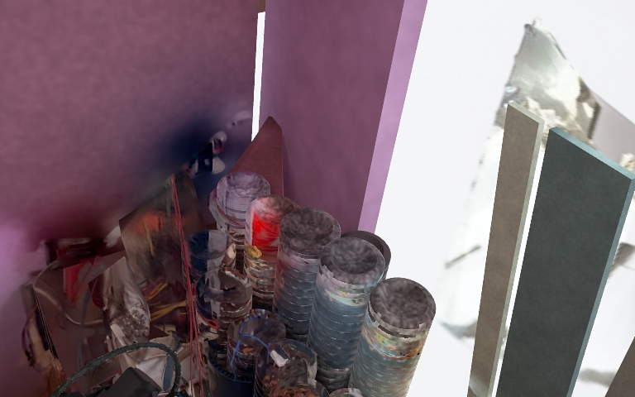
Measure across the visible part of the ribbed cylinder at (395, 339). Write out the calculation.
Physical size ≈ 12.7 cm
Edges: (361, 331), (423, 346)
Size in pixels = √((423 − 361)² + (346 − 331)²) = 64 px
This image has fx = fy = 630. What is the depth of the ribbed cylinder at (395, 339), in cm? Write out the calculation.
Distance from the camera = focal length × physical size ÷ size in pixels = 630 × 12.7 ÷ 64 = 125.0 cm
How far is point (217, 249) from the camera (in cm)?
152.8
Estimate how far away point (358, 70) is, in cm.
138.6
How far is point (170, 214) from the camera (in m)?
1.738
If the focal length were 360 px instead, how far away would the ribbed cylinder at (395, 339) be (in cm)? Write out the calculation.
Distance from the camera = focal length × physical size ÷ size in pixels = 360 × 12.7 ÷ 64 = 71.4 cm
